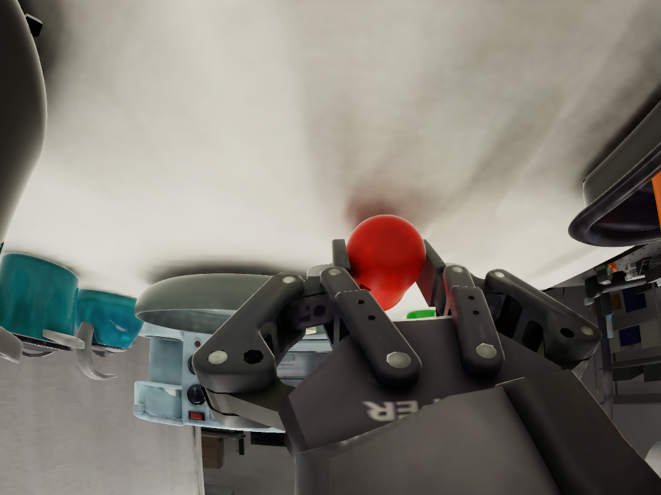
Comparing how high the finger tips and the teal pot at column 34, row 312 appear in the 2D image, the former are higher.
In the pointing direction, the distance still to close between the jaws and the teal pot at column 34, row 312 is 1 cm.
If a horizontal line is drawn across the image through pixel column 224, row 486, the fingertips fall above it.
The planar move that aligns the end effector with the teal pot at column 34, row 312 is 31 cm to the left and 7 cm down.
